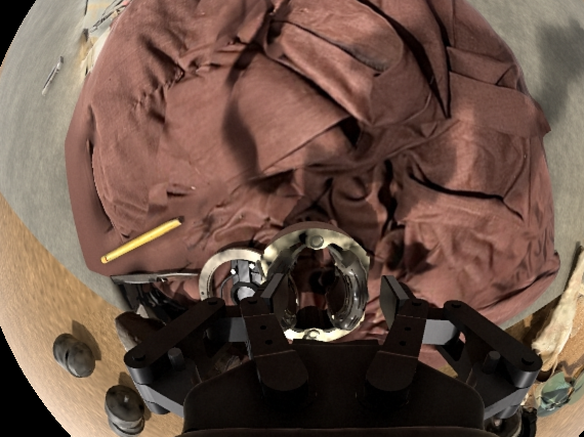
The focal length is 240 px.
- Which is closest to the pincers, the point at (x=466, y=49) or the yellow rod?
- Of the point at (x=466, y=49) and the yellow rod, the fingers are closer to the yellow rod.
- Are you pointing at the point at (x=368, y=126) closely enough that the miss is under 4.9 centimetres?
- No.
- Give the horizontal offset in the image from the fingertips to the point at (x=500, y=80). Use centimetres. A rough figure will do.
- Lining my fingers up with the point at (x=500, y=80) takes a sideways move of 20 centimetres right.
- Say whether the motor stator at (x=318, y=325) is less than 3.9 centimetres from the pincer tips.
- No.
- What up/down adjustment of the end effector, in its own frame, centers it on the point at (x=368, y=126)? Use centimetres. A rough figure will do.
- In gripper coordinates, the vertical correction needed to align with the point at (x=368, y=126) is 12 centimetres up.
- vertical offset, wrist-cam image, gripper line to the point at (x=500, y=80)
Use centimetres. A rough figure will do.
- To bring the jaws onto the point at (x=500, y=80) vertically in the wrist view, the gripper should travel 19 centimetres up.
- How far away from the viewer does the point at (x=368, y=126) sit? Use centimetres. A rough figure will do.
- As far as I can tell, the point at (x=368, y=126) is 21 centimetres from the camera.
